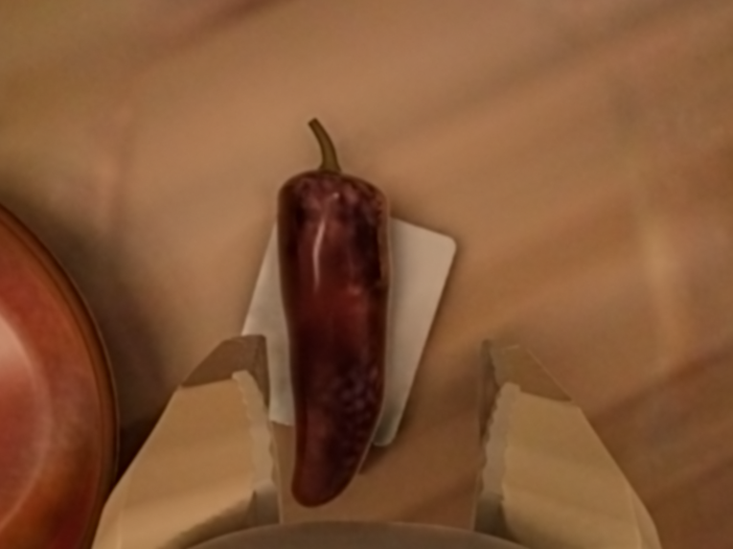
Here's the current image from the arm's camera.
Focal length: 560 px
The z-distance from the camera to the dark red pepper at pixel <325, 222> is 193 mm.
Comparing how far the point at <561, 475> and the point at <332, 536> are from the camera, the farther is the point at <561, 475>.
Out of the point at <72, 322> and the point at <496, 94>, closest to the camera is the point at <72, 322>.
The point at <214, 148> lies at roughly 242 mm from the camera.
